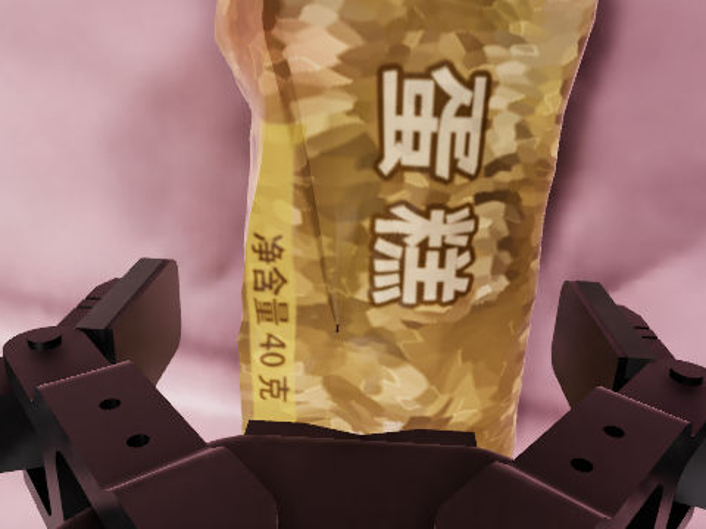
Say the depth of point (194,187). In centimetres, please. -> 15.9
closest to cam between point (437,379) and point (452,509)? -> point (452,509)
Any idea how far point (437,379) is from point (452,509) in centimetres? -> 7.7
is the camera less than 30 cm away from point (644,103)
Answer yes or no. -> Yes
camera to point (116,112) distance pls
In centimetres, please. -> 15.3
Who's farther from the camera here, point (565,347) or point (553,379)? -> point (553,379)
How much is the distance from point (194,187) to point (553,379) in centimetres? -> 10.3
